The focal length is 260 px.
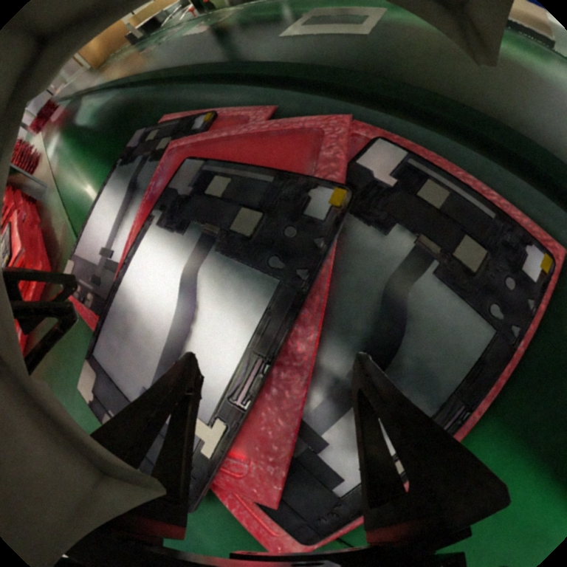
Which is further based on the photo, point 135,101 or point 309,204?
point 135,101

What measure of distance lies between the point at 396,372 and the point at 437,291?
5.1cm

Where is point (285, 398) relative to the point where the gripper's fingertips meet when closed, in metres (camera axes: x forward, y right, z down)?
(0.034, 0.004, 0.031)

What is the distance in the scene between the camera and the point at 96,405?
173mm

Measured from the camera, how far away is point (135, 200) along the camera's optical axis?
0.242m

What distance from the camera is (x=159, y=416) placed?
0.064 metres

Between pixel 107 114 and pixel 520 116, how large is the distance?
0.750 m

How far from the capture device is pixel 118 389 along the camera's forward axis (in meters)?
0.168

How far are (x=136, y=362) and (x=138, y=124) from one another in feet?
1.261

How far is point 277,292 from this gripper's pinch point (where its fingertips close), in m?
0.054

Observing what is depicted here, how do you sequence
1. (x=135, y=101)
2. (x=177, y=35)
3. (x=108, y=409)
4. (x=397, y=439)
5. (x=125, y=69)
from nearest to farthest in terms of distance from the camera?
(x=397, y=439)
(x=108, y=409)
(x=135, y=101)
(x=177, y=35)
(x=125, y=69)

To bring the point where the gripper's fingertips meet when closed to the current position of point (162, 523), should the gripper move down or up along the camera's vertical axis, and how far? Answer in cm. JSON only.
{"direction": "down", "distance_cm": 4.3}

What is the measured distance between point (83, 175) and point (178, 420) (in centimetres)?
50.3

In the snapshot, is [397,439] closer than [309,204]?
Yes

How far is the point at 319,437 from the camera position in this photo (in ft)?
0.421

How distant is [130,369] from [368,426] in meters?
0.173

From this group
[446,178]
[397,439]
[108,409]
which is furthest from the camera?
[108,409]

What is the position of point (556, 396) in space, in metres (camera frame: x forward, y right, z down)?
(0.093, 0.180, 0.074)

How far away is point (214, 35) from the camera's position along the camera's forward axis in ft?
1.184

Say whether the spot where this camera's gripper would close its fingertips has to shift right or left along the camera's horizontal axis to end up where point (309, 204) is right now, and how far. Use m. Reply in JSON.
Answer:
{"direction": "right", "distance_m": 0.020}

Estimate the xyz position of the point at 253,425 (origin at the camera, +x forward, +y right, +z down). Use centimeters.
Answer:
(13.7, -1.7, 8.3)

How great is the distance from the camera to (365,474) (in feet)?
0.247

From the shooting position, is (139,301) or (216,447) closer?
(216,447)

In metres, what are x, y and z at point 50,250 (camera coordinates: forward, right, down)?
(0.324, -0.403, -0.057)

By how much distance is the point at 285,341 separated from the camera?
0.141m

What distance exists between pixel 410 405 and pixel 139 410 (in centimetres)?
7.9

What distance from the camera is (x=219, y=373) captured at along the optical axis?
148 mm
